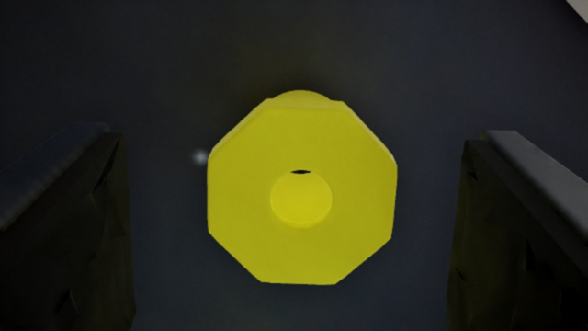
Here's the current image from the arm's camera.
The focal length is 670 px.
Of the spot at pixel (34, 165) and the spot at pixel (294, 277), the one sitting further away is the spot at pixel (294, 277).
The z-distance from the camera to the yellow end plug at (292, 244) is 3.3 in.
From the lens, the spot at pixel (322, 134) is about 3.1 in away.
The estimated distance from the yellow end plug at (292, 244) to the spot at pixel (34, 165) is 1.4 in.
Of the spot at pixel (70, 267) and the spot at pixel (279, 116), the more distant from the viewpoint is the spot at pixel (279, 116).
